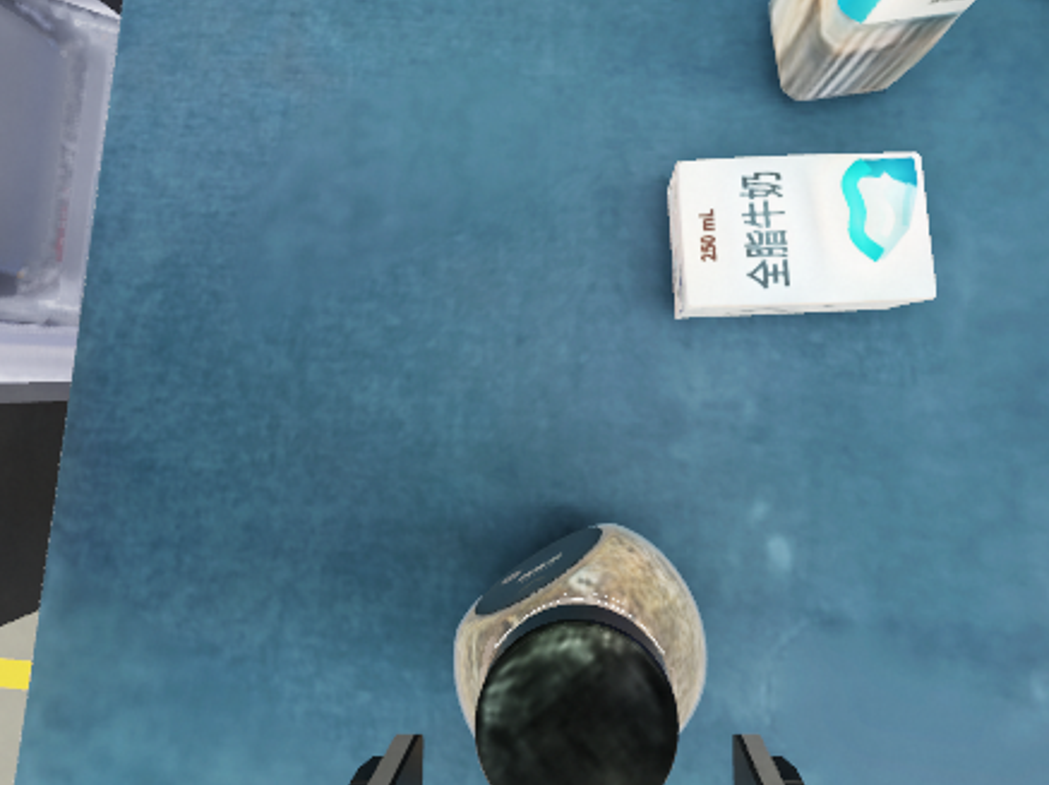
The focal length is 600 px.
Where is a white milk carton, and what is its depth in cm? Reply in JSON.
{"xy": [786, 243], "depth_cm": 25.1}
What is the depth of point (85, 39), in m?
0.463
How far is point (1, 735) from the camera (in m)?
0.957
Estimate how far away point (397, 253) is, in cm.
29.5
